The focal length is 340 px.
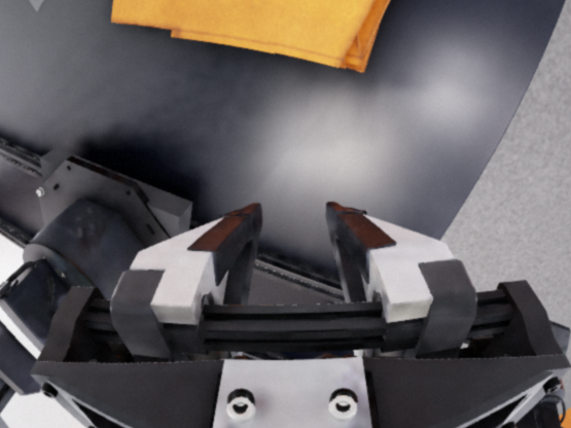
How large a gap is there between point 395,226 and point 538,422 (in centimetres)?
33.8

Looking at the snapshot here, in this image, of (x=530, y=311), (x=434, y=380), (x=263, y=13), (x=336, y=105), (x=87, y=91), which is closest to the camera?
(x=434, y=380)

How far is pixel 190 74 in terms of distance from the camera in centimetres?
26.1

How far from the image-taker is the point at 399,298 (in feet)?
0.26

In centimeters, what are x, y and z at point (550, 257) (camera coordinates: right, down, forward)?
(105.1, 17.0, 104.2)

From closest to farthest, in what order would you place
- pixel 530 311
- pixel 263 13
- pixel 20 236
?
pixel 530 311
pixel 263 13
pixel 20 236

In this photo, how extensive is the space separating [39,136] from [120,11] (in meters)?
0.21

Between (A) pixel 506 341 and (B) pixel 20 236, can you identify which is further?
(B) pixel 20 236

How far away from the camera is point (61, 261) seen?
0.814 ft

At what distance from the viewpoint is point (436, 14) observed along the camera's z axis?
194 millimetres

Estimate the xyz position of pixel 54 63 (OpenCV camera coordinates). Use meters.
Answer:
(-0.250, -0.162, 0.279)

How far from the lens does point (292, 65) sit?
240 mm

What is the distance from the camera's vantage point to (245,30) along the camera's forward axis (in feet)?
0.68

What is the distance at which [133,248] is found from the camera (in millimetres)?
304

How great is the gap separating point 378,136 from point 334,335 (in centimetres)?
20.3

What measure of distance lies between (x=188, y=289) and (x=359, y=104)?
208 mm

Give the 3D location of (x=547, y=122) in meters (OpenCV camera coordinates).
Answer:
(0.820, -0.291, 0.809)

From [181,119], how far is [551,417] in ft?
1.61

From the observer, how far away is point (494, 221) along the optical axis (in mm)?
1036

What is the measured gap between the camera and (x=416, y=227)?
290mm

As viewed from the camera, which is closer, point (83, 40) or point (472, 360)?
point (472, 360)

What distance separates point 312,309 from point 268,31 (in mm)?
190
